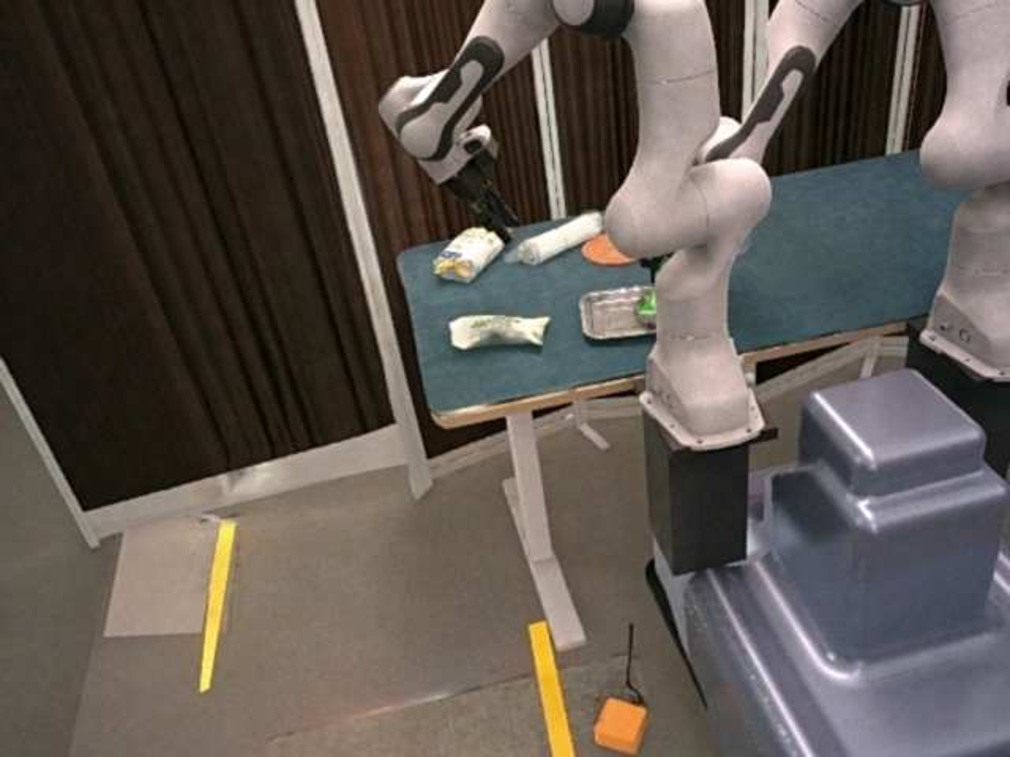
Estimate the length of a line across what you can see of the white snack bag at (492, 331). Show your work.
True span ~ 17.6 cm
Endpoints: (451, 331), (542, 331)
Span in pixels = 542 - 451 = 91 px
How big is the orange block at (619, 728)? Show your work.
True span ~ 11.5 cm
Endpoints: (612, 747), (633, 695)
Span in pixels = sqrt((633 - 612)**2 + (747 - 695)**2) = 56 px
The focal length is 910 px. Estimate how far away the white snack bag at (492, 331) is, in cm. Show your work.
Depth = focal length * true span / span in pixels = 910 * 17.6 / 91 = 176.0 cm
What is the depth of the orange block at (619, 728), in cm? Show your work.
Depth = focal length * true span / span in pixels = 910 * 11.5 / 56 = 186.9 cm
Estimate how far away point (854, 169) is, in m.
2.212
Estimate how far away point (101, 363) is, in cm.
224.3
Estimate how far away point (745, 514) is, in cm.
160.7
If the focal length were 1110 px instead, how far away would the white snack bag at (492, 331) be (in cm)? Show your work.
Depth = focal length * true span / span in pixels = 1110 * 17.6 / 91 = 214.7 cm
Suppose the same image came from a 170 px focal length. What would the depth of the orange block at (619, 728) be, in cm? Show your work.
Depth = focal length * true span / span in pixels = 170 * 11.5 / 56 = 34.9 cm
